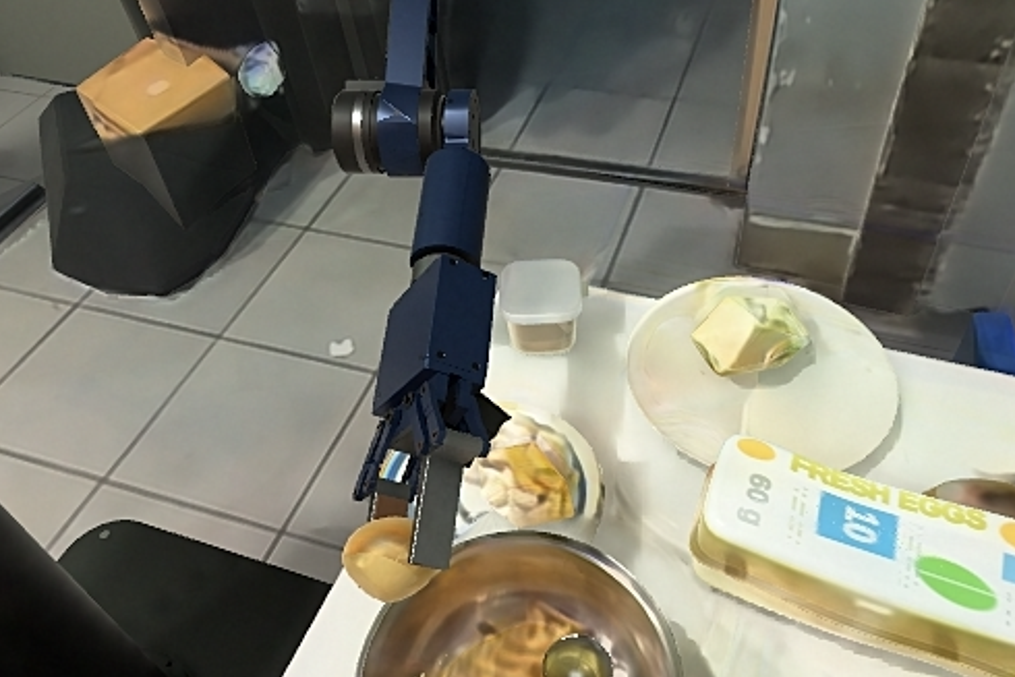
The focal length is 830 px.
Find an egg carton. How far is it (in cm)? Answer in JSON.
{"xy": [955, 607], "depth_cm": 55.0}
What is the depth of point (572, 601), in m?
0.629
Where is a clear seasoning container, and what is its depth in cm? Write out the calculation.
Pixel: (545, 303)
Edges: (543, 258), (543, 353)
Size in the image = 353 - 258 = 95 px
Real size ≈ 9.7 cm
Distance = focal length × real size / size in the image = 830 × 9.7 / 95 = 84.7 cm
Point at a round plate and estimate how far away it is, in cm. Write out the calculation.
Pixel: (506, 475)
Edges: (480, 497), (563, 476)
Size in the image = √((563 - 480)² + (497 - 476)²) = 86 px
Real size ≈ 7.6 cm
Distance = focal length × real size / size in the image = 830 × 7.6 / 86 = 73.3 cm
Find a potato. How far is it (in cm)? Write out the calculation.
Pixel: (386, 545)
Edges: (367, 523), (404, 597)
Size in the image = √((404 - 367)² + (597 - 523)²) = 83 px
Real size ≈ 4.3 cm
Distance = focal length × real size / size in the image = 830 × 4.3 / 83 = 43.0 cm
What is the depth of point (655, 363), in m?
0.817
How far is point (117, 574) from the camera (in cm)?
109.0
